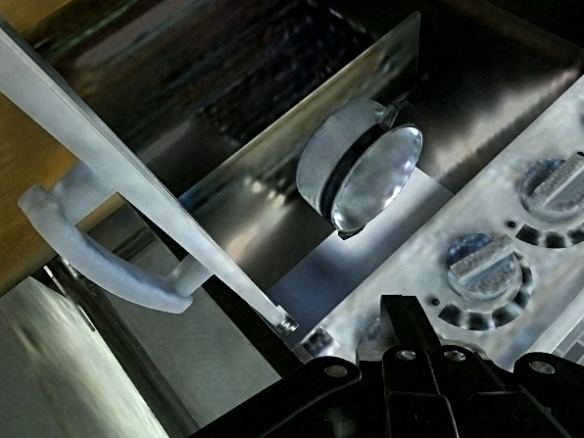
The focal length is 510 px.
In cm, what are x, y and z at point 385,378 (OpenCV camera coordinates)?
(2.1, 3.6, 11.4)

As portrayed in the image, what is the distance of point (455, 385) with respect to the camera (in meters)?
0.112

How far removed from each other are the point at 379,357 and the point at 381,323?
3.5cm

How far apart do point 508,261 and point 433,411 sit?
215mm

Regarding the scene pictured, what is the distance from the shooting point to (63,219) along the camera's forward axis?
0.148m

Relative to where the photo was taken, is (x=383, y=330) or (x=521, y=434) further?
(x=383, y=330)

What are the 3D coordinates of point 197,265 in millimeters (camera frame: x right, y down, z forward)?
(-41, 20, 219)

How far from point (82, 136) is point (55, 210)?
3.1cm

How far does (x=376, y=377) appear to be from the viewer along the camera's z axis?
12.4 centimetres

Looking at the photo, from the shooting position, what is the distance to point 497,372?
0.126 m

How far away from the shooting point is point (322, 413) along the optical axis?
116mm

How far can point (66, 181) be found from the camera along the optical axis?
15.0cm

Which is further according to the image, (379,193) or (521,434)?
(379,193)

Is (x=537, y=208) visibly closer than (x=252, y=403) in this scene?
No

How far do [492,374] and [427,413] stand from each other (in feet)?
0.094

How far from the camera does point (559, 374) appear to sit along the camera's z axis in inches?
4.49

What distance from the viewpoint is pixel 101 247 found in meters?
0.183
